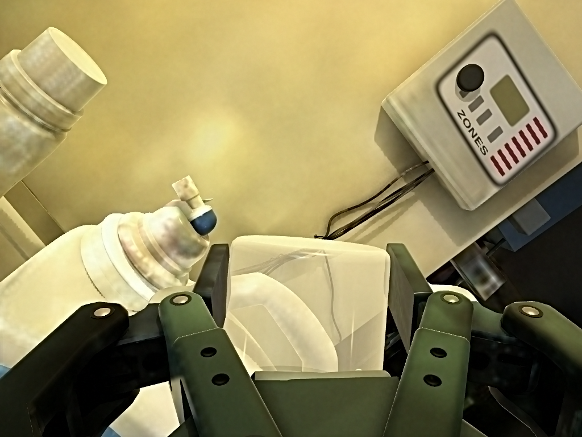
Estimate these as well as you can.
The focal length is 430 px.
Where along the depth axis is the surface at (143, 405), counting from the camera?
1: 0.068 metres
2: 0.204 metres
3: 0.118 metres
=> 2
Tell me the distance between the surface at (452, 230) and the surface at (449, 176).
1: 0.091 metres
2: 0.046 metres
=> 1
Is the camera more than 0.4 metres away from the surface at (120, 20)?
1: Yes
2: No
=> 1
